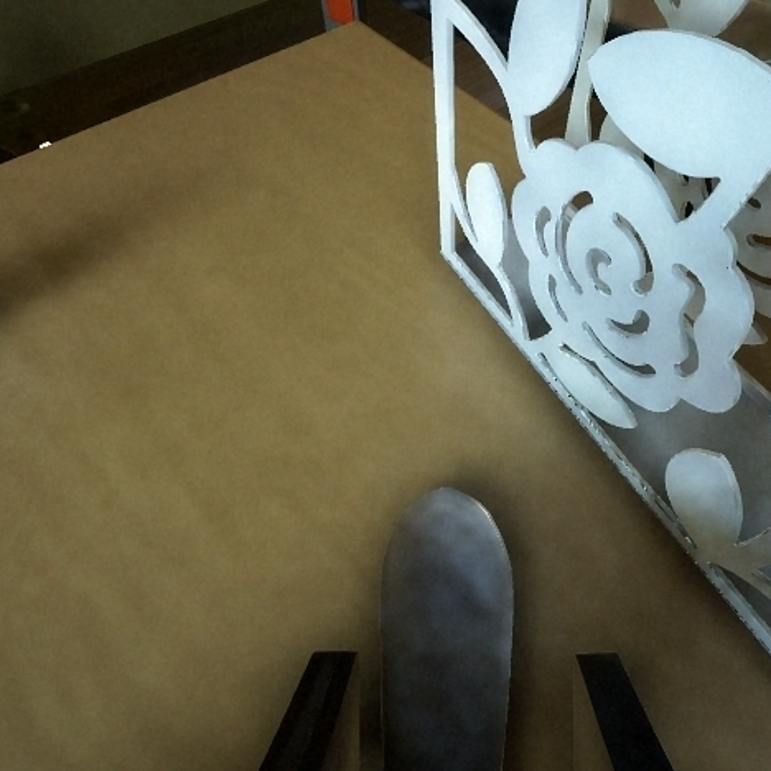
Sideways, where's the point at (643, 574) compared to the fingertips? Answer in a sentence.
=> For the fingers to line up with the point at (643, 574), the hand should shift 1.4 inches right.
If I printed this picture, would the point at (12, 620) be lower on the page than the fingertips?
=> No.
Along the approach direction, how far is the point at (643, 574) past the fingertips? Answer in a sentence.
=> Depth-wise, along the approach, the point at (643, 574) lies in front of the fingers by 0.8 inches.
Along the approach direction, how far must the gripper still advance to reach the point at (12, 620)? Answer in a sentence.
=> Looking down the gripper's axis, the fingertips are behind the point at (12, 620) by 0.5 inches.
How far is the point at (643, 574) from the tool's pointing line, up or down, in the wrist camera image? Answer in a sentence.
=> Looking through the wrist camera, the vertical separation between the gripper's forward line and the point at (643, 574) is 0.5 inches up.
